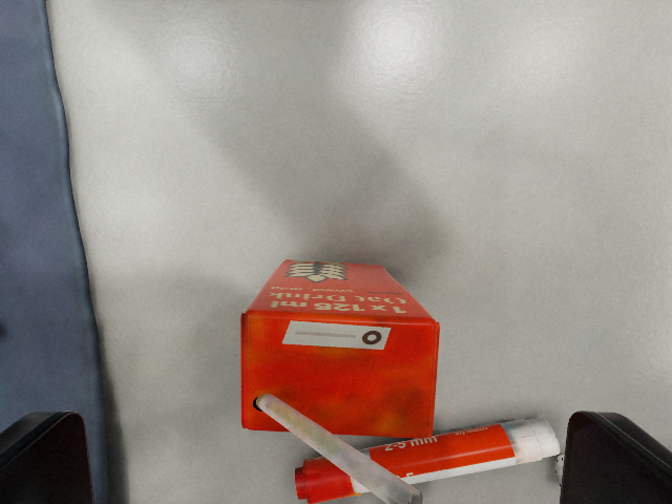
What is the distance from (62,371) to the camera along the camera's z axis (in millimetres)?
183

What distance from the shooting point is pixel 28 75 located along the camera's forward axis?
166 millimetres

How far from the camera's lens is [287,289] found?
117 mm

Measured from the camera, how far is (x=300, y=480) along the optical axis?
0.179 metres

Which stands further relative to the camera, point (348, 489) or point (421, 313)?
point (348, 489)

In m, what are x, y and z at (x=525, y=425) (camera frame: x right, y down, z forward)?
(0.088, 0.080, 0.177)

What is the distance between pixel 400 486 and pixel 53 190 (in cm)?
18.8

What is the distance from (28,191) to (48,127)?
0.100 ft

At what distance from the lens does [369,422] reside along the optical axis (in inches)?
3.81

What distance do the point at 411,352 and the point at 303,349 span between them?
0.026m

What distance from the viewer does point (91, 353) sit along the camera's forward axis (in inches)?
7.18

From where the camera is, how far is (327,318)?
93mm

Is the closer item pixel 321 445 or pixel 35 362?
pixel 321 445

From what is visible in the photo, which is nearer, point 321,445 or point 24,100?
point 321,445

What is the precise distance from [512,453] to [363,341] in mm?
126

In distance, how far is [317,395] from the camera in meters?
0.096

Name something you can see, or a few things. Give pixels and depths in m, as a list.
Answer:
- straw (342, 459): 0.071 m
- red small carton (362, 338): 0.093 m
- red marker (541, 440): 0.173 m

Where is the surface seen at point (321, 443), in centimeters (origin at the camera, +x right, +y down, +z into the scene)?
(-0.3, 3.8, 7.6)
